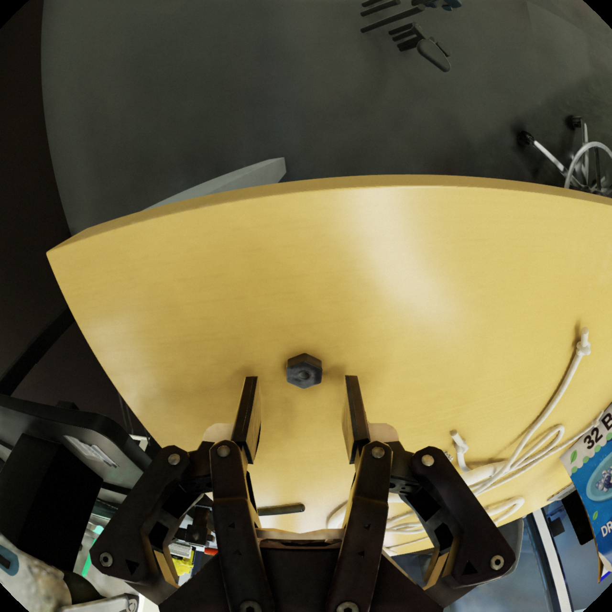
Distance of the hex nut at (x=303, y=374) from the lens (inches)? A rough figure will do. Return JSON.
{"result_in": 6}
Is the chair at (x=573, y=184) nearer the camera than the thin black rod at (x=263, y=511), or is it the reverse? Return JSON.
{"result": "thin black rod"}
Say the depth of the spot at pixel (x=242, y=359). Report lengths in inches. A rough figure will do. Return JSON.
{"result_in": 6}
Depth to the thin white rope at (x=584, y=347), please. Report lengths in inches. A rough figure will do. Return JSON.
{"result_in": 5}
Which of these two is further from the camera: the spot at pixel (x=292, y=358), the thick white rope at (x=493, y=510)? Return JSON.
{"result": "thick white rope at (x=493, y=510)"}
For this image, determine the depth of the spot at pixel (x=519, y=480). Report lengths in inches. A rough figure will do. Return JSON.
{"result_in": 11}
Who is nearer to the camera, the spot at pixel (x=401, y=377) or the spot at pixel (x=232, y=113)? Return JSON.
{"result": "spot at pixel (x=401, y=377)"}
